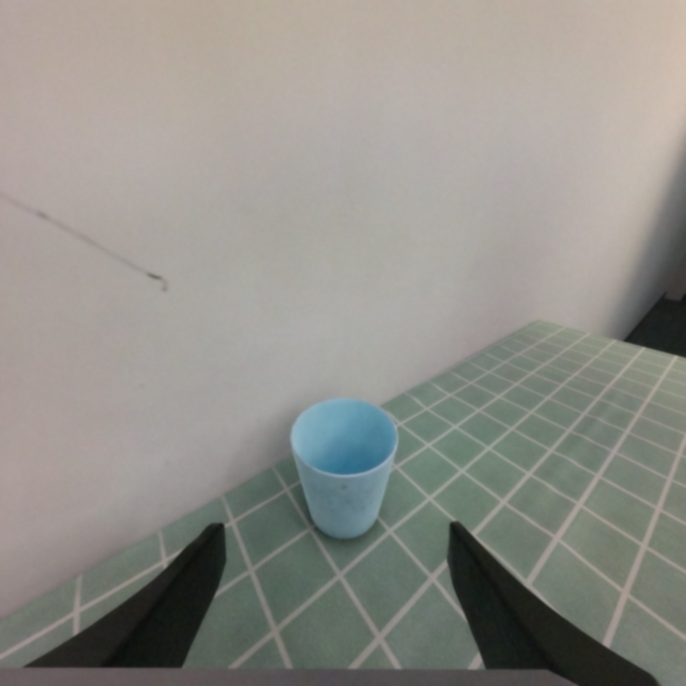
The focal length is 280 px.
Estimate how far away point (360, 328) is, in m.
0.286
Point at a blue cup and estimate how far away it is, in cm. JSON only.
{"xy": [366, 437], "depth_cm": 23.7}
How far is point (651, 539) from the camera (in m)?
0.210
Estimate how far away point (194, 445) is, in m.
0.215
